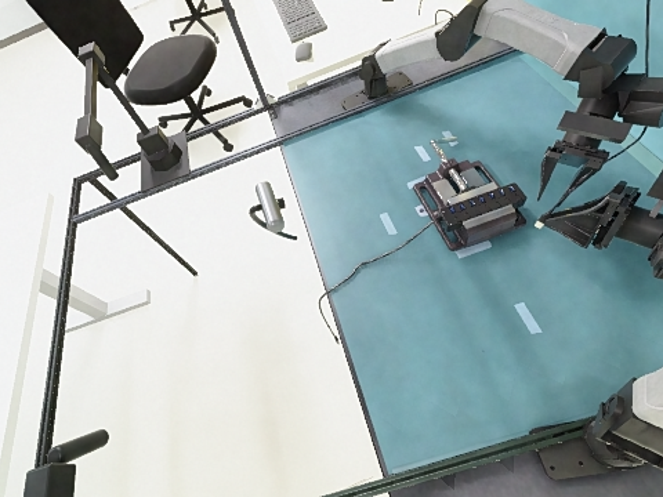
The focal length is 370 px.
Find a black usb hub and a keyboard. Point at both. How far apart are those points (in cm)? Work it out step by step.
Black usb hub: at (508, 192), depth: about 75.1 cm
Keyboard: at (307, 24), depth: about 132.5 cm
Difference in the image plane: about 79.1 cm
Depth difference = 132.5 - 75.1 = 57.4 cm
Distance = sqrt(difference in the image plane^2 + depth difference^2) = sqrt(79.1^2 + 57.4^2) = 97.7 cm
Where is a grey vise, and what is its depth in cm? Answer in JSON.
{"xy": [466, 170], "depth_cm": 83.5}
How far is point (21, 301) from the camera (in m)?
1.08
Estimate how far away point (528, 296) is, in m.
0.70
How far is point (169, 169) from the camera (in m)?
1.11
